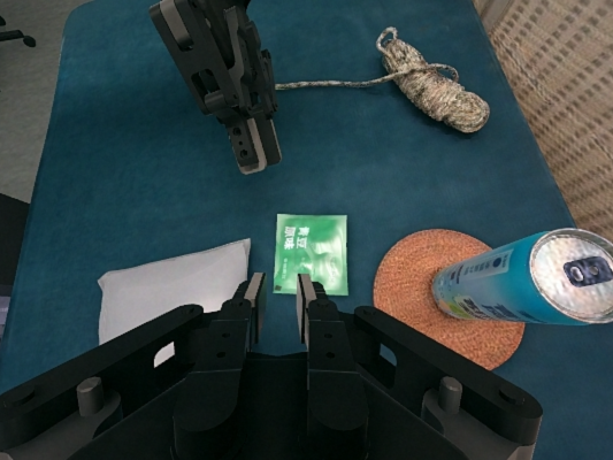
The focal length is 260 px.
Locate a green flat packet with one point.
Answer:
(304, 247)

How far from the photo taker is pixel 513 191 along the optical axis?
33.2cm

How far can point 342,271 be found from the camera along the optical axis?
306 mm

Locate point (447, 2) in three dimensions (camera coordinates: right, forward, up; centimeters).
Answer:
(22.6, 43.1, 36.5)

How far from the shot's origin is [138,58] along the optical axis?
44.4 cm

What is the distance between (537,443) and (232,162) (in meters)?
0.454

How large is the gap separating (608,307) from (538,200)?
222 millimetres

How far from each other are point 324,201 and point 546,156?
0.452 metres

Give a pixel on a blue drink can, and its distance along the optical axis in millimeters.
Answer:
(556, 288), 156 millimeters

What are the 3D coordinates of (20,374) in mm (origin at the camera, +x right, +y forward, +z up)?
(-345, 303, -174)

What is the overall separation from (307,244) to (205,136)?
22.9 cm

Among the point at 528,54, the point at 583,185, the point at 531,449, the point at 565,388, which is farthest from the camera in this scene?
the point at 583,185

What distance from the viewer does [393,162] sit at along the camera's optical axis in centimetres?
35.4

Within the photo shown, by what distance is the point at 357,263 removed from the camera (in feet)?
1.041

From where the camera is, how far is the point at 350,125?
37.5 centimetres

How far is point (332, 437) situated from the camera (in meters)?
0.048

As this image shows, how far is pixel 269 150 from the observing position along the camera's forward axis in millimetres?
234

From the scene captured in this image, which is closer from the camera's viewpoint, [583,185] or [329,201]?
[329,201]
